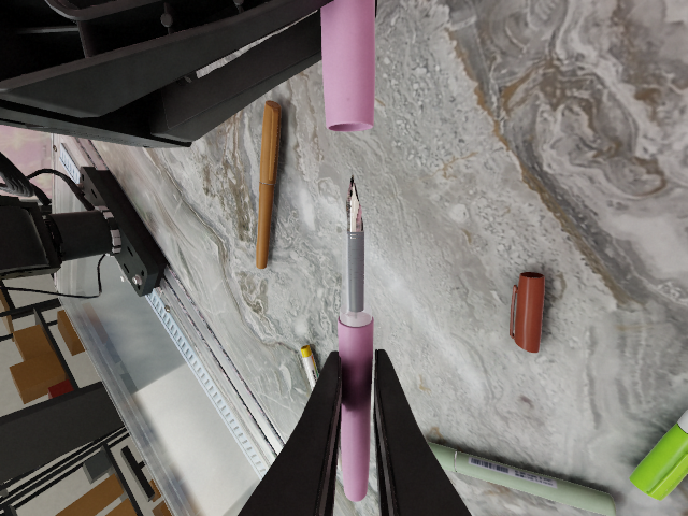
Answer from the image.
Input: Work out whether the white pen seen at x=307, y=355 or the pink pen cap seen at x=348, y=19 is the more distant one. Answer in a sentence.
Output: The white pen is the farther one.
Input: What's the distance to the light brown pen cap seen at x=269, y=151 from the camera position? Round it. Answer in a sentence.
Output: I'd estimate 8 in.
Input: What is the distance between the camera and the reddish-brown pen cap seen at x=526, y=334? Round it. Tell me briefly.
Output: 6 in or so.
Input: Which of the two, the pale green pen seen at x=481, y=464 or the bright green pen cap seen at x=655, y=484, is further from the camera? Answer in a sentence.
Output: It would be the pale green pen.
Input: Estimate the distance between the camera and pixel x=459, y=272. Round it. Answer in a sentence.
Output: It's about 7 in away.
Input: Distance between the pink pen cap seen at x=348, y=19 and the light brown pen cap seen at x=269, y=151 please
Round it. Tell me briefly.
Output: 6 in
